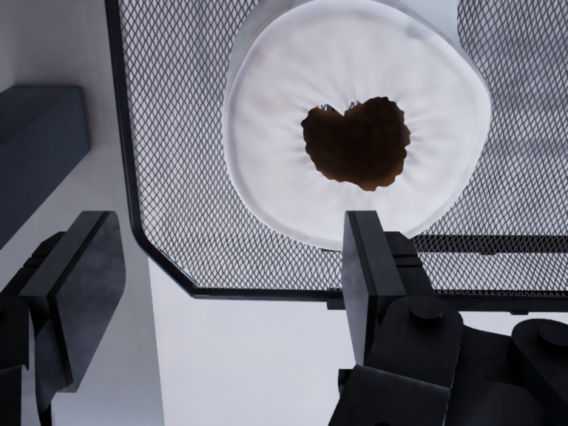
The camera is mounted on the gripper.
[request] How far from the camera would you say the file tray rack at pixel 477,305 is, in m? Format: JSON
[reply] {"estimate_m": 0.313}
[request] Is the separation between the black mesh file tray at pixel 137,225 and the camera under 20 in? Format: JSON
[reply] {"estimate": true}
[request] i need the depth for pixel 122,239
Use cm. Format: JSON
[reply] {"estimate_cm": 133.4}
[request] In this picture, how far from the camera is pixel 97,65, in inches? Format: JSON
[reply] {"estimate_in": 45.4}
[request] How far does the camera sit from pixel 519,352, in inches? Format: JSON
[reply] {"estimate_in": 3.3}
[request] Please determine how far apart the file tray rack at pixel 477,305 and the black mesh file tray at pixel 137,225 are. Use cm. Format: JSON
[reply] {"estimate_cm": 19.9}
